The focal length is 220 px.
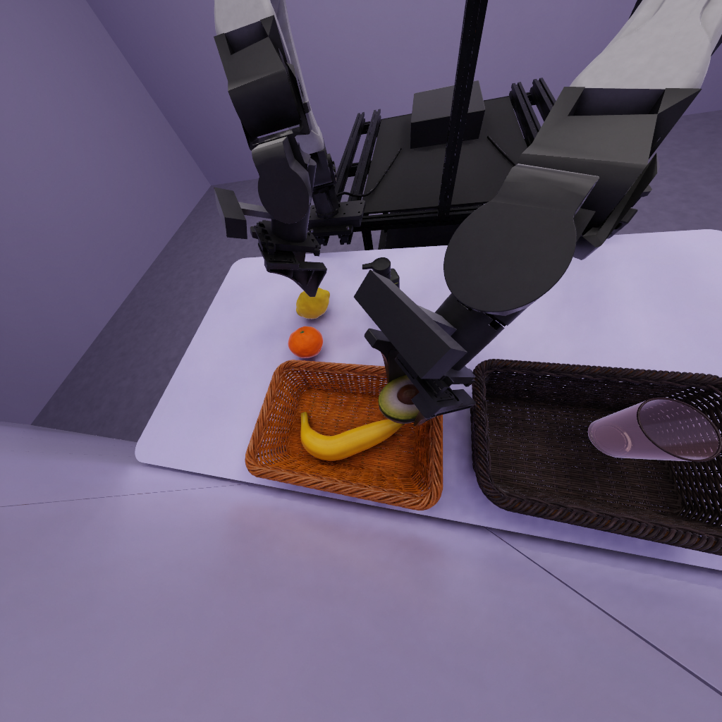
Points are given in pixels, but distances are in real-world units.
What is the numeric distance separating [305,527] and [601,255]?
0.749 m

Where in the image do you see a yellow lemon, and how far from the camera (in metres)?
(315, 307), 0.493 metres

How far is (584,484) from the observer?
1.010ft

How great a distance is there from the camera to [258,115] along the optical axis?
0.816ft

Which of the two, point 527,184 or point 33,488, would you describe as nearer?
point 527,184

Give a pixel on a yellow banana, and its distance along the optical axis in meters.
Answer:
(318, 445), 0.356 meters

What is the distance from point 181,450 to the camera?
44.3 cm

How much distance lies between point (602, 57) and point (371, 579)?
1.173 ft

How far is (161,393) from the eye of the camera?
4.727ft

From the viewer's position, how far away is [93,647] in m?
0.069

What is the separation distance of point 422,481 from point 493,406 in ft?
0.590

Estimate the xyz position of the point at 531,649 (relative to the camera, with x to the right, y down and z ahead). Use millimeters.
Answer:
(75, 126, 96)

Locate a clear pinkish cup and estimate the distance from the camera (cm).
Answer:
[684, 430], 26.2 cm

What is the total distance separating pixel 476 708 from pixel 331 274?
0.641 metres

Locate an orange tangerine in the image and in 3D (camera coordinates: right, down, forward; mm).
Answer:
(303,343), at (-115, -36, 437)

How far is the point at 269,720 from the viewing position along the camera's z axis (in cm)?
5.7

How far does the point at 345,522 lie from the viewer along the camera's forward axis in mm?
253

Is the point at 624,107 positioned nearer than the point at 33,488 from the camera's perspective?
Yes

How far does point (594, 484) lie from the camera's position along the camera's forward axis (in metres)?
0.306

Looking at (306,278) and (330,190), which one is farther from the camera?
(330,190)

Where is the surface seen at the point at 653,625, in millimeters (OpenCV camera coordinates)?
(173, 157, 129)
